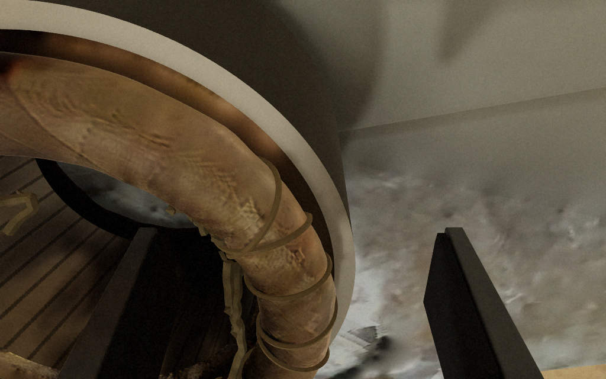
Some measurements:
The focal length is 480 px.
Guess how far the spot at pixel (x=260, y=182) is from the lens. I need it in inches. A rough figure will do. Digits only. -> 4
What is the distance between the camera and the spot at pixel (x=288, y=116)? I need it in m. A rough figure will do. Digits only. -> 0.10
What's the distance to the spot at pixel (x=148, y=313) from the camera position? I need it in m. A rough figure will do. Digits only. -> 0.10
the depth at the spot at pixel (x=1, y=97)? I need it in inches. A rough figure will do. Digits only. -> 3
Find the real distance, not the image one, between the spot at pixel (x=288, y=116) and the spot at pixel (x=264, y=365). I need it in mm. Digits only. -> 62
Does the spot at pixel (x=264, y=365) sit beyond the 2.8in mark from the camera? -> yes
